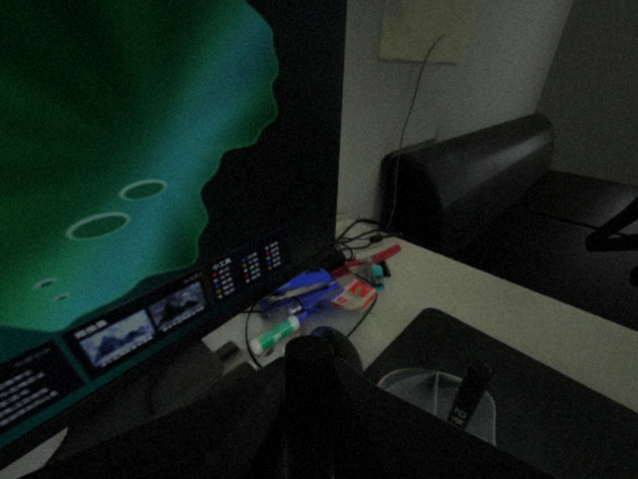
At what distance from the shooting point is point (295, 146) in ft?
1.002

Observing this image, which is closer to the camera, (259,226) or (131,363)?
(131,363)

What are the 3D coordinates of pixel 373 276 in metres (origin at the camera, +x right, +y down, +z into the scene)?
(0.090, 0.062, 0.495)

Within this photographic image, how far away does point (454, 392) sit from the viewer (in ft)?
0.807

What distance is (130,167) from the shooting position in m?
0.195

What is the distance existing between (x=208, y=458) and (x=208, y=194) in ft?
0.776

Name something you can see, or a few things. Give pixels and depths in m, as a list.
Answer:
- black marker (473,378): 0.204 m
- small teal block (375,274): 0.498 m
- red white packet (356,296): 0.462 m

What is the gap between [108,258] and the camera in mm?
204

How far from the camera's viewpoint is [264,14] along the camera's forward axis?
231 millimetres

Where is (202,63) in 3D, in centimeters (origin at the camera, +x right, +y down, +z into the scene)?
(-8.1, -12.3, 20.8)

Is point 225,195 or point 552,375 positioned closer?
point 225,195

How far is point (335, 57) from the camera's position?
307 mm

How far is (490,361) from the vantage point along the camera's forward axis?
14.90 inches

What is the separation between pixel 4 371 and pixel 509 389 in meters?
0.454

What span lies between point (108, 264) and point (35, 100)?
103mm

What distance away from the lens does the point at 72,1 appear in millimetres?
150

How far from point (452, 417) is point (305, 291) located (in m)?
0.272

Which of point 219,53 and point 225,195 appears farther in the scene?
point 225,195
